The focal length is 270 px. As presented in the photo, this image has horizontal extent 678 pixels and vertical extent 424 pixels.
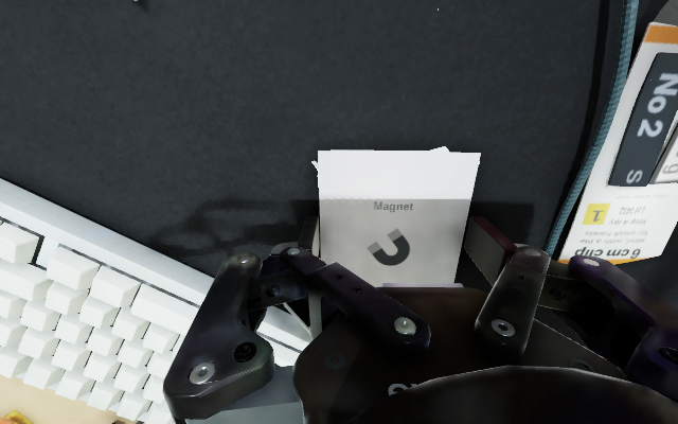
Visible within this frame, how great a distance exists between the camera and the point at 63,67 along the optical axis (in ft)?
0.46

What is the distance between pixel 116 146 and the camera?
0.15m

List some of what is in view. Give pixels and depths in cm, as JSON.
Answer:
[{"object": "braided cable", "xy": [611, 108], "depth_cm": 12.7}]

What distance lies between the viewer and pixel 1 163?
6.29 inches

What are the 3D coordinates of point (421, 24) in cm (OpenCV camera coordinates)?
(3.9, -8.9, 12.9)

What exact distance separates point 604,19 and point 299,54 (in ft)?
0.47

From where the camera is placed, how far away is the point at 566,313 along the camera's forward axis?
0.11 m

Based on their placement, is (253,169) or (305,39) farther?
(253,169)

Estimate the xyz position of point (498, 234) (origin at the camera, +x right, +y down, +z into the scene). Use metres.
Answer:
(0.079, 0.011, 0.134)

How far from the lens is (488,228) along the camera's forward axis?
0.14m

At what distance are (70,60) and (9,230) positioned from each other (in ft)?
0.32

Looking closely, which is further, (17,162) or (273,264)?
(17,162)

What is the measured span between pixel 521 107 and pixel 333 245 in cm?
12.5

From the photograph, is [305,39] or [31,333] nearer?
[305,39]

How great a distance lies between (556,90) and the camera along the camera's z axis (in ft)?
0.45

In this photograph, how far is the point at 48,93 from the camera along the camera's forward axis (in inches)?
5.68

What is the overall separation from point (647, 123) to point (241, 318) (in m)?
0.20

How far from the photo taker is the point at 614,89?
0.12m
